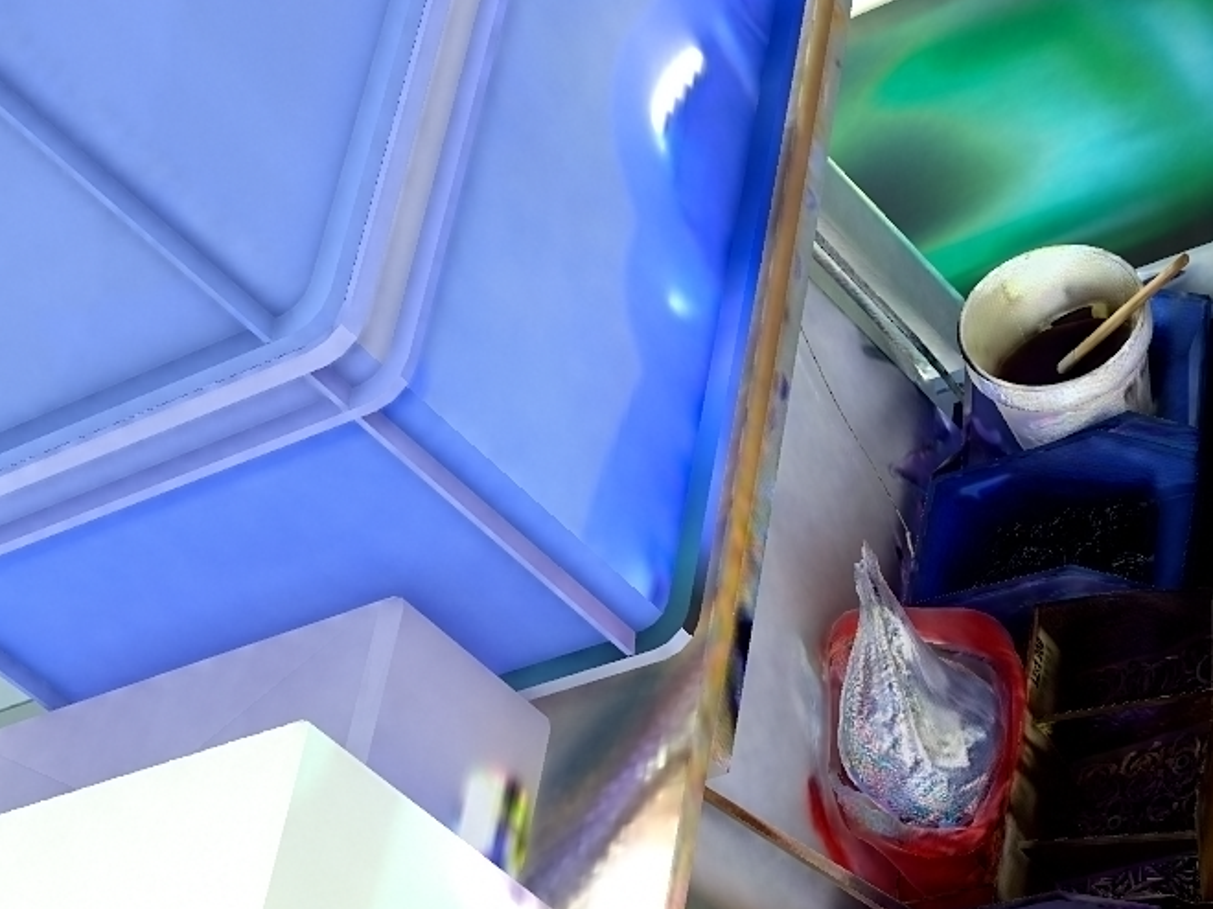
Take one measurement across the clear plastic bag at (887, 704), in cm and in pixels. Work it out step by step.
Physical size ≈ 8.7 cm
Endpoints: (839, 747), (941, 658)
Apparent size = √((941 − 839)² + (747 − 658)²) = 135 px
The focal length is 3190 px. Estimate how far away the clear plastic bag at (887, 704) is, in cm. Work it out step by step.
Distance = focal length × physical size / apparent size = 3190 × 8.7 / 135 = 205.6 cm
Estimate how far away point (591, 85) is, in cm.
165.8
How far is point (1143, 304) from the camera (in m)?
2.147
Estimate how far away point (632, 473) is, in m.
1.593
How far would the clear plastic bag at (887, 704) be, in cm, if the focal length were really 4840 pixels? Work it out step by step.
Distance = focal length × physical size / apparent size = 4840 × 8.7 / 135 = 311.9 cm
